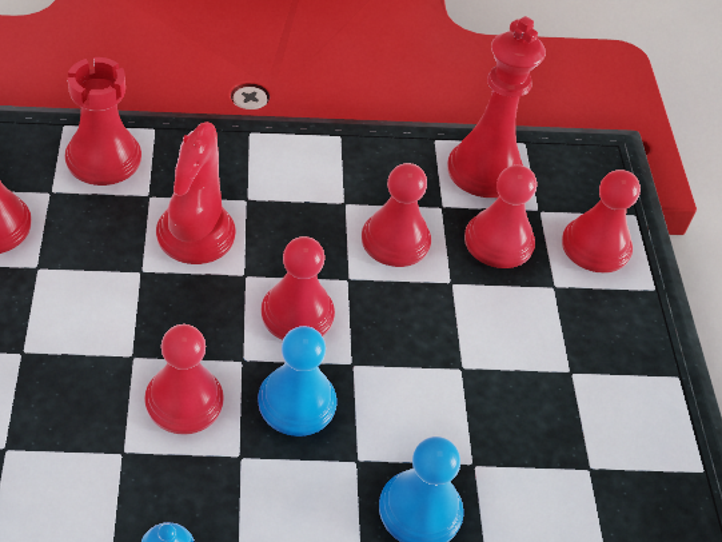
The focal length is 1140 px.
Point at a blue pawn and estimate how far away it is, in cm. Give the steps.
Location: (298, 398)
Opposite edges: (275, 369), (336, 399)
Size in pixels = √((336 − 275)² + (399 − 369)²) = 68 px
Real size ≈ 1.3 cm
Distance from the camera = focal length × real size ÷ size in pixels = 1140 × 1.3 ÷ 68 = 21.8 cm
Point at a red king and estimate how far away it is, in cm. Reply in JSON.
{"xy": [470, 174], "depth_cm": 25.3}
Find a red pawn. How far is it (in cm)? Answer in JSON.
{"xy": [170, 405], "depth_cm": 21.0}
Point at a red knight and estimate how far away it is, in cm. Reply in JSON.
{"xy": [198, 208], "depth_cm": 23.0}
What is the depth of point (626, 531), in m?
0.203
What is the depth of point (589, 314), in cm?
23.5
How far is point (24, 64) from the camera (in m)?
0.289
